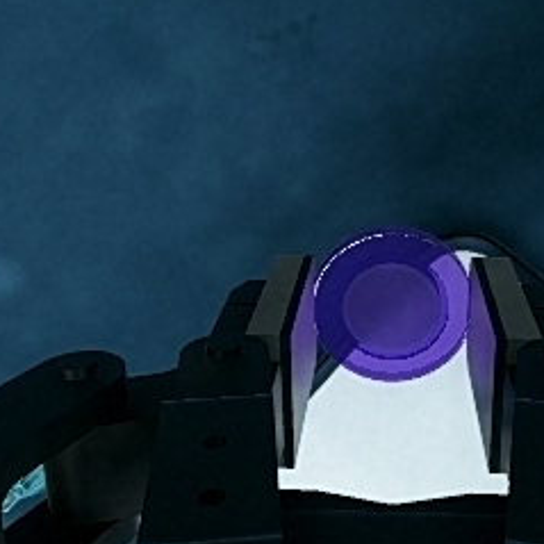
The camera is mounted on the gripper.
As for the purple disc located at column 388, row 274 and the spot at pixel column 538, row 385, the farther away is the purple disc located at column 388, row 274.
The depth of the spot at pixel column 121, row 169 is 21.2 centimetres.
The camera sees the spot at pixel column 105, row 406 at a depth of 11.0 centimetres.
